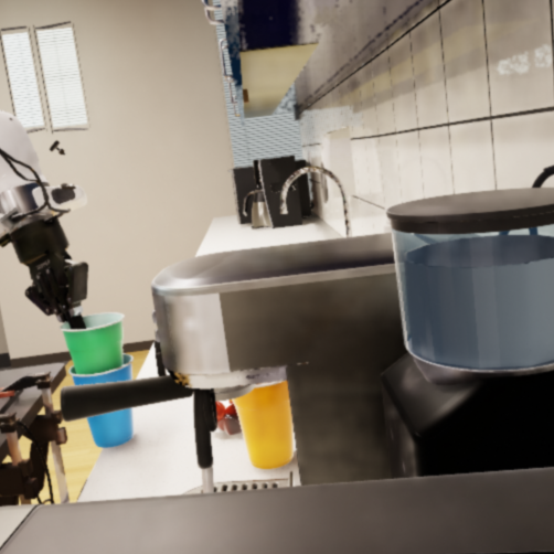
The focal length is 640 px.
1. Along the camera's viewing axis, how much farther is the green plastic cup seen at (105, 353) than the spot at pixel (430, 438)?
about 57.4 cm
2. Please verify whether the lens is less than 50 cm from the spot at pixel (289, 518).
yep
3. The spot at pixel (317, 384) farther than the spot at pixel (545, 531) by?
about 31.3 cm
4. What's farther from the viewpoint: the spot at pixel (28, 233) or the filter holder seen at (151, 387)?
the spot at pixel (28, 233)
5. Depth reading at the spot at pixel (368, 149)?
about 189.4 cm
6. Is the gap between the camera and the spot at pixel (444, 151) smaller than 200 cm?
yep
